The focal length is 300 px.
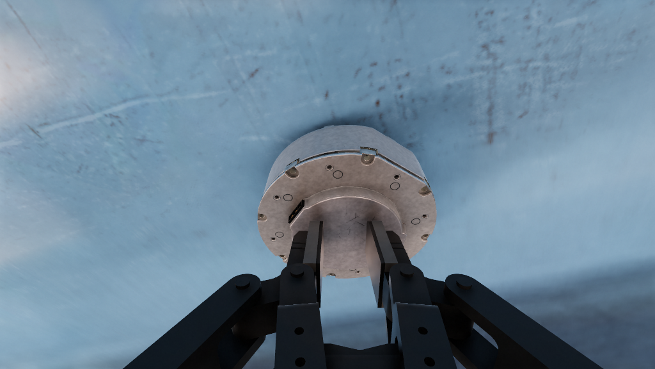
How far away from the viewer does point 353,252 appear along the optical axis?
0.555 feet

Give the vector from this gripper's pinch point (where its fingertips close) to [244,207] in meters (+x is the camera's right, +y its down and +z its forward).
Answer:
(-0.066, -0.013, 0.061)

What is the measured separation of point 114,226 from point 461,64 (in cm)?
24.9

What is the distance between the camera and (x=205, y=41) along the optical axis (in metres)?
0.143

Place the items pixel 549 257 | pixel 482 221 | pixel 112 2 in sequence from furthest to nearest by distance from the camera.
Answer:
pixel 549 257 → pixel 482 221 → pixel 112 2

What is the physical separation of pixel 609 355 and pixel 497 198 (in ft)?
1.065

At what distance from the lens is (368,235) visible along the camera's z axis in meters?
0.147

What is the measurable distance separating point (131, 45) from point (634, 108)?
0.261m

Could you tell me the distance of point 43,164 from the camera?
0.187 meters

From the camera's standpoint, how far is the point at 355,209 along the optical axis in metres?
0.148

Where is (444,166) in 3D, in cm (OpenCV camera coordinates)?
(7.2, -1.1, 18.8)

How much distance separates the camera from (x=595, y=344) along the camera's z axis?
339 millimetres

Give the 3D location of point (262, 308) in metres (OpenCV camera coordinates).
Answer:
(-0.022, 0.042, 0.103)

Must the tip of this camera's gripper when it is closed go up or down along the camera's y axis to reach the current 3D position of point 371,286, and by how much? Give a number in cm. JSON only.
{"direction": "down", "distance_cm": 6.1}

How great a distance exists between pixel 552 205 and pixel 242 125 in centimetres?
21.0

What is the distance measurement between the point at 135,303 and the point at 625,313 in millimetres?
471

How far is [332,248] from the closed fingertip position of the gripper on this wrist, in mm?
20

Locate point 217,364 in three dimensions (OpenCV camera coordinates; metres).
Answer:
(-0.032, 0.053, 0.090)

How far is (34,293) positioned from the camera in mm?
275

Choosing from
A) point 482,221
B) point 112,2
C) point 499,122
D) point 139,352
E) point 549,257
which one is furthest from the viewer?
point 139,352

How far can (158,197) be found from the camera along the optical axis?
20.4cm

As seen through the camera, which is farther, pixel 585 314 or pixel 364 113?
pixel 585 314

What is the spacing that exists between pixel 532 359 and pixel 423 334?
29mm

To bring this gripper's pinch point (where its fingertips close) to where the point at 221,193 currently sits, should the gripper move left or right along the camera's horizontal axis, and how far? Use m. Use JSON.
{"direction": "left", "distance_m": 0.079}

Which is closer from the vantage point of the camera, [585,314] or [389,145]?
[389,145]

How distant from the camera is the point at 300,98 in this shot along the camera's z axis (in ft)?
0.527

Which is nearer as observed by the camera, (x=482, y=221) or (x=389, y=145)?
(x=389, y=145)
